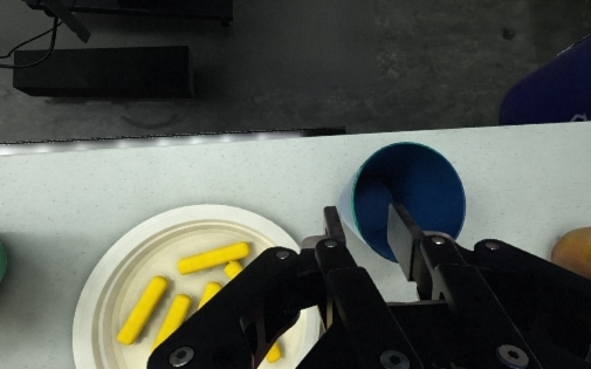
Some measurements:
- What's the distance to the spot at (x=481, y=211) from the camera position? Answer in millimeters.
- 301 mm
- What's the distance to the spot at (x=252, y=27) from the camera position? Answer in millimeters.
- 1193 mm
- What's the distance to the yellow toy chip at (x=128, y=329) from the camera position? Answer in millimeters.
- 245 mm
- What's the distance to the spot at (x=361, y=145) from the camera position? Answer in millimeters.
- 291 mm
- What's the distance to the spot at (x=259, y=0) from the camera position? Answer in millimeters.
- 1205 mm
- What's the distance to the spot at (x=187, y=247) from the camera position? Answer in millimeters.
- 264 mm
